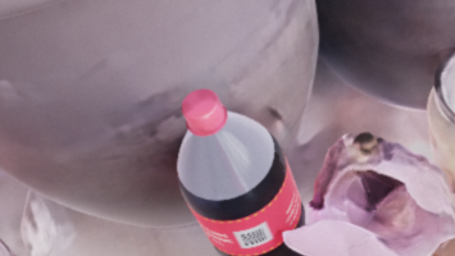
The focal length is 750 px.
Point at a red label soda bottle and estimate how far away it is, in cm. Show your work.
Position in the image: (254, 209)
Edge pixels: (201, 226), (292, 174)
Size in the image = √((292 - 201)² + (226 - 174)²) = 105 px
True size ≈ 10.0 cm
Distance from the camera = focal length · true size / size in the image = 750 · 10.0 / 105 = 71.4 cm
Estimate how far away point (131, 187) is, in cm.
76.1
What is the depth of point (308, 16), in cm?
80.3
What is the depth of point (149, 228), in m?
0.966
